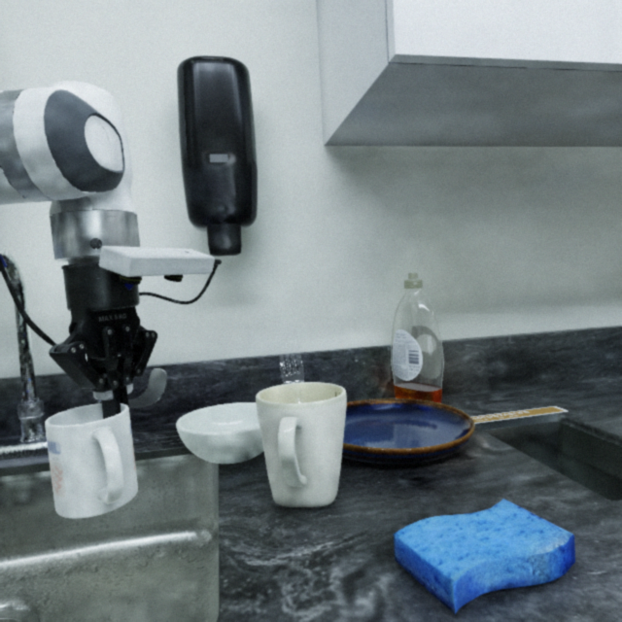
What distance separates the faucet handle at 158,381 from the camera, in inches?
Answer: 26.8
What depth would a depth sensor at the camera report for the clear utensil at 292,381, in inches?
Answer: 21.0
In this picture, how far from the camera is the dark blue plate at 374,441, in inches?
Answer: 24.3
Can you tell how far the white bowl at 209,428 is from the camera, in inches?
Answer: 26.1
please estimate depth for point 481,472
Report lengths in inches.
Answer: 20.9
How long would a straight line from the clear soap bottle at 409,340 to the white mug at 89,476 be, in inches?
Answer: 20.0
